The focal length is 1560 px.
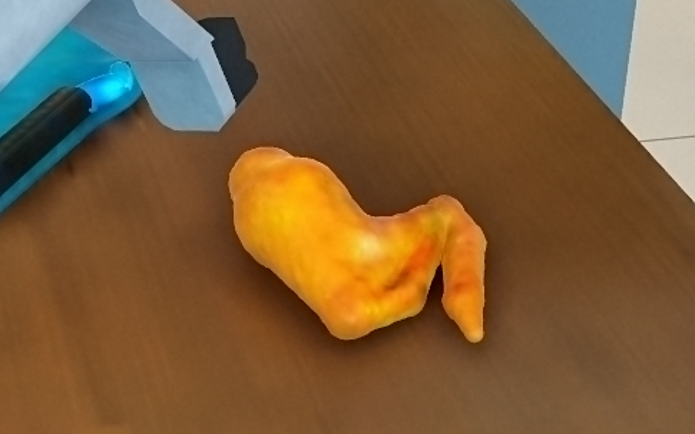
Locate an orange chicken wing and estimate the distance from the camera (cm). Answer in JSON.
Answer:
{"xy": [307, 235], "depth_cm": 34.6}

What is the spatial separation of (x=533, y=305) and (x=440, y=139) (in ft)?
0.257

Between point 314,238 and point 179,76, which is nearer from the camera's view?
point 179,76

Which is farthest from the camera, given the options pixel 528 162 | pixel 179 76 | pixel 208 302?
pixel 528 162

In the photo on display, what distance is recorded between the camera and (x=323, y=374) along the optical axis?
33.5cm

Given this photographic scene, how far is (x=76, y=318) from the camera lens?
35.0 cm

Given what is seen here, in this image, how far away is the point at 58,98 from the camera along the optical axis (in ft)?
1.370

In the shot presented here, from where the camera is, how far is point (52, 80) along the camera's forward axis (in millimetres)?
441

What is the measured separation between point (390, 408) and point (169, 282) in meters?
0.067

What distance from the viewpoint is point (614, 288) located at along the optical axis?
1.194ft

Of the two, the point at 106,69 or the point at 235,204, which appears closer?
the point at 235,204

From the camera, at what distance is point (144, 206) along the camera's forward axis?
0.390 meters

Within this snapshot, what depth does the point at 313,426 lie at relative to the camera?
32.0 centimetres

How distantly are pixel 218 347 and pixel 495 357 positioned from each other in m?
0.061

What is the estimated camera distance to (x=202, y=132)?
16.64 inches

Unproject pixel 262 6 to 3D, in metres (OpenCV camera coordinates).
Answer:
(-0.027, -0.066, 0.491)

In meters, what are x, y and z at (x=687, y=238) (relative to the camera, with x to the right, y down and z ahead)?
(0.083, 0.005, 0.383)

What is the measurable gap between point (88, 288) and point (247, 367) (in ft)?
0.157
